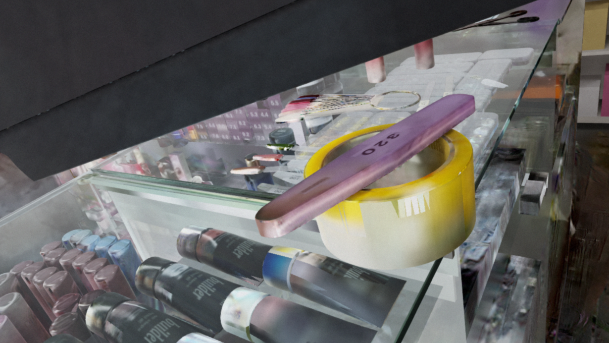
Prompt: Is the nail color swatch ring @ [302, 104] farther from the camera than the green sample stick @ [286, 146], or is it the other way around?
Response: nail color swatch ring

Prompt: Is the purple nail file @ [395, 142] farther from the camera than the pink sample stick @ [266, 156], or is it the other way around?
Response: pink sample stick

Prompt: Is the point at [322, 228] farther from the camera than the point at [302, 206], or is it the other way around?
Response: point at [322, 228]

